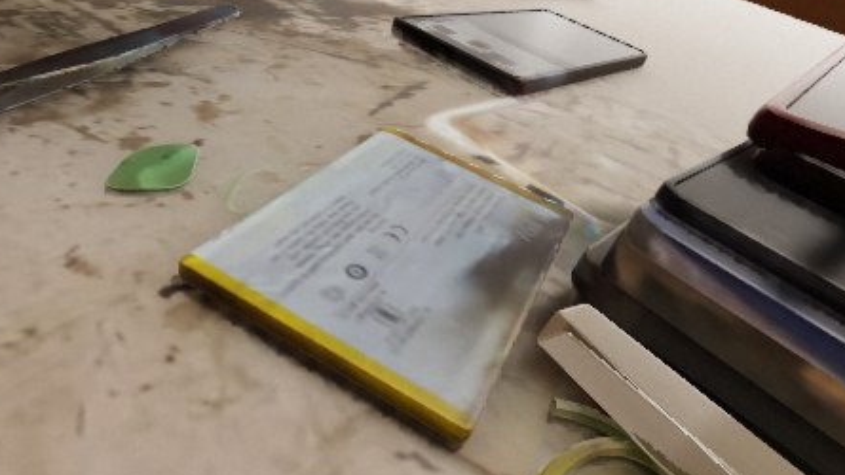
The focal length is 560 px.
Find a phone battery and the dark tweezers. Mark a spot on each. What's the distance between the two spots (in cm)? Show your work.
Phone battery: at (354, 280), depth ≈ 11.5 cm
Dark tweezers: at (116, 54), depth ≈ 17.3 cm
Gap across the image ≈ 10.1 cm
Depth gap = 17.3 − 11.5 = 5.8 cm
Distance = √(gap across the image² + depth gap²) = √(10.1² + 5.8²) = 11.6 cm
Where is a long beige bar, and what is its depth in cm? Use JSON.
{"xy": [616, 367], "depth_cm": 10.0}
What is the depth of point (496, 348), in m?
0.108
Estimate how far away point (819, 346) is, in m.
0.085
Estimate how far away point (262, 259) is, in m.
0.113
